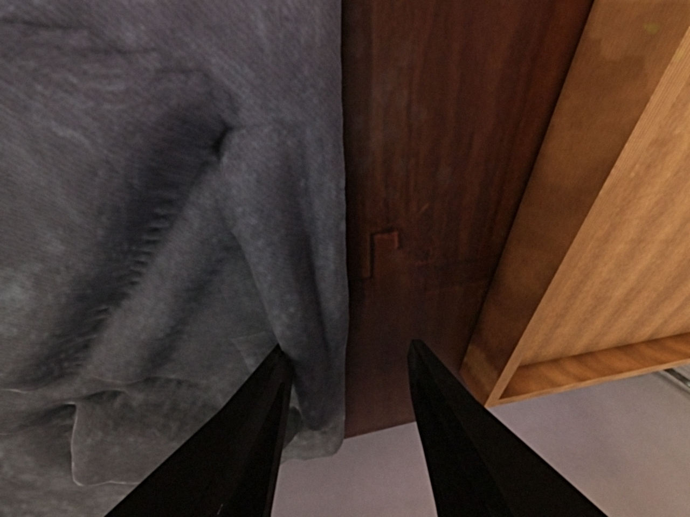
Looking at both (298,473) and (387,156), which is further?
(298,473)

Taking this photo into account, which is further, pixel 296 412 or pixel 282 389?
pixel 296 412

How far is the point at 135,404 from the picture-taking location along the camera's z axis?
90 millimetres

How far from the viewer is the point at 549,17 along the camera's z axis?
2.54 inches

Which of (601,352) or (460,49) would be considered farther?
(601,352)

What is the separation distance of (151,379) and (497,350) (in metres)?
0.17

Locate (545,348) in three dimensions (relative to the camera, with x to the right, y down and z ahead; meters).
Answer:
(0.134, 0.060, 0.146)

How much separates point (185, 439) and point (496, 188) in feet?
0.56

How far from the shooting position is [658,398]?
0.808ft

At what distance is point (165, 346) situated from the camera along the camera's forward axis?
0.261 ft

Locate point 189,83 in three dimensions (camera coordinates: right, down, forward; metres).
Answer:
(-0.031, -0.035, 0.044)

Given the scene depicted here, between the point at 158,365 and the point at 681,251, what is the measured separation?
10.21 inches

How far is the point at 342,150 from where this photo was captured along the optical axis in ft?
0.20

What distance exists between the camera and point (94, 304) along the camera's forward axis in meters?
0.06

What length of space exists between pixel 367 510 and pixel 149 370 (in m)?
0.24

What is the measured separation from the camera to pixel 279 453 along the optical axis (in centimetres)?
8.0

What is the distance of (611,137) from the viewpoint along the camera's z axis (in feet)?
0.21
